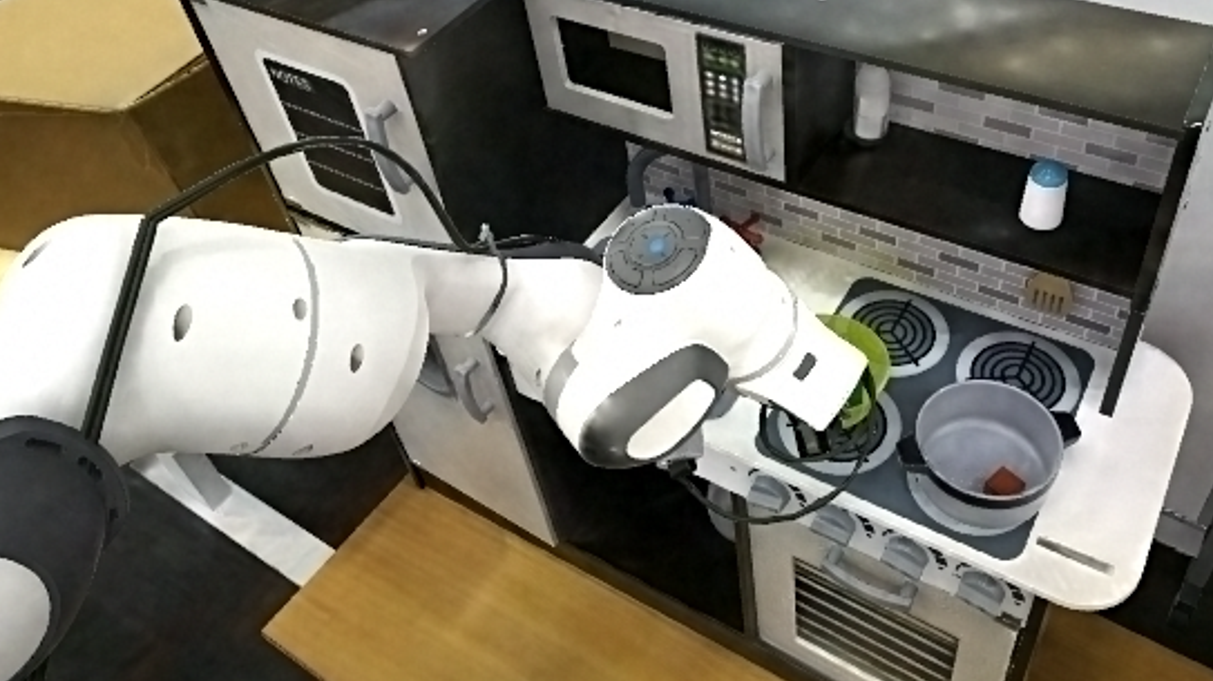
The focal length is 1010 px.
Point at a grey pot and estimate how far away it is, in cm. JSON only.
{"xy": [986, 411], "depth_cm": 94.8}
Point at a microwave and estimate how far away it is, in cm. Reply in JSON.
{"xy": [660, 77], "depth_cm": 93.8}
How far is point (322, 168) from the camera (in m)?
1.06
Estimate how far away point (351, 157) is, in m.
1.01
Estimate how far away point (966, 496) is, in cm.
84.6
